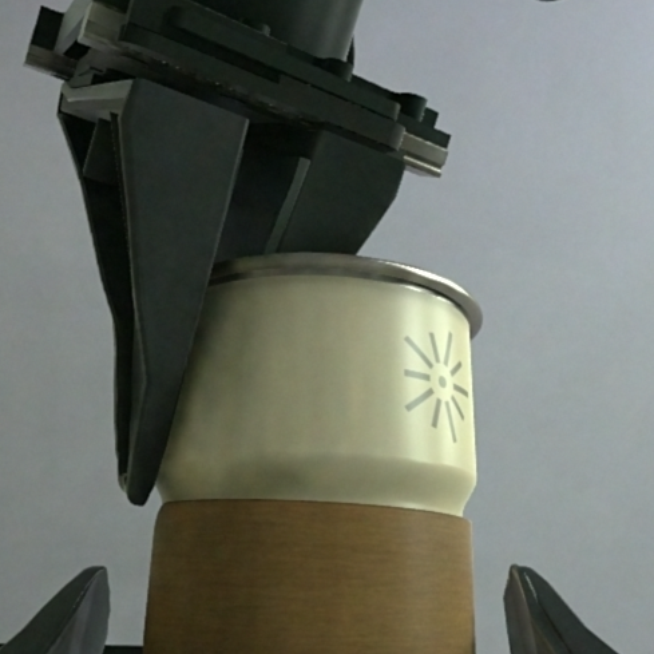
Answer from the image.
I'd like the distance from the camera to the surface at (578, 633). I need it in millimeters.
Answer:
131 mm or so.
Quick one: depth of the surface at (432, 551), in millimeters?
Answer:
I'd estimate 131 mm.
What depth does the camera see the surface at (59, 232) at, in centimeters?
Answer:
Approximately 57.0 cm.
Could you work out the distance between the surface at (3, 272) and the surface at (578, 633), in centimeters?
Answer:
I get 53.6 cm.
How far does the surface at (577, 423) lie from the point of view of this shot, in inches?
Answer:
The surface at (577, 423) sits about 25.6 in away.
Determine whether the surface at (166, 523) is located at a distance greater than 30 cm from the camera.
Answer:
No
